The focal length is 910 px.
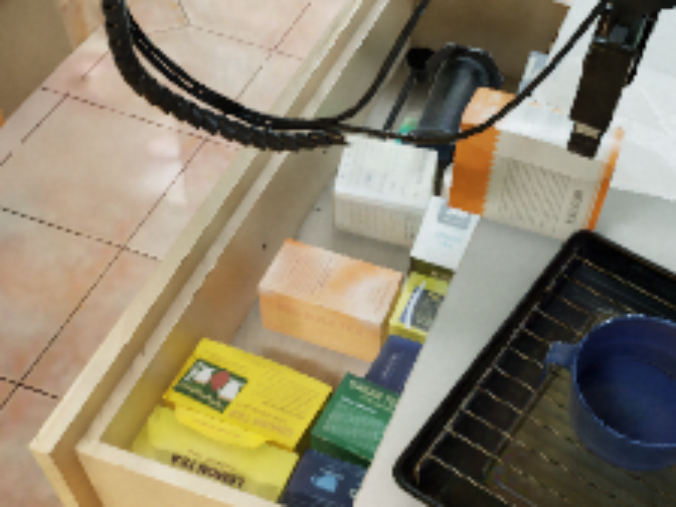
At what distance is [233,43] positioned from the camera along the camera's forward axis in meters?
2.46

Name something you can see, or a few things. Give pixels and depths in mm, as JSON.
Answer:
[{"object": "blue cup", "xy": [659, 378], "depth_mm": 653}]

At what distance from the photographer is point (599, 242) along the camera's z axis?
0.75 metres

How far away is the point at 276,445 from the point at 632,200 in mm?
391

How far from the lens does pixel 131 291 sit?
1.94 meters

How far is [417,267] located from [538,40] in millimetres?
434

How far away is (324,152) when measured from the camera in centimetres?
107.3

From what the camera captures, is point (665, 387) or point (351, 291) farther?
point (351, 291)

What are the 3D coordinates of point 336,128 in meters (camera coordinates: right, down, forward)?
(0.000, -0.072, 0.540)

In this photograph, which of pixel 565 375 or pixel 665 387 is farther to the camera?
pixel 565 375

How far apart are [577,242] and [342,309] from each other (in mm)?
256

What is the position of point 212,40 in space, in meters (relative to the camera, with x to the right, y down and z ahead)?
(-0.311, -0.543, 2.462)

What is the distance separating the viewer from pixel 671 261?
77.0 cm

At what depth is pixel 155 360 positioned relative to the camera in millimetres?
815

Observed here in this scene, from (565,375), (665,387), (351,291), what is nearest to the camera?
(665,387)

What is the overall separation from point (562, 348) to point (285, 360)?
1.284 feet

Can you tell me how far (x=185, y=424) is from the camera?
819 mm

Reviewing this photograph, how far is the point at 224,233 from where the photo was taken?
898 millimetres
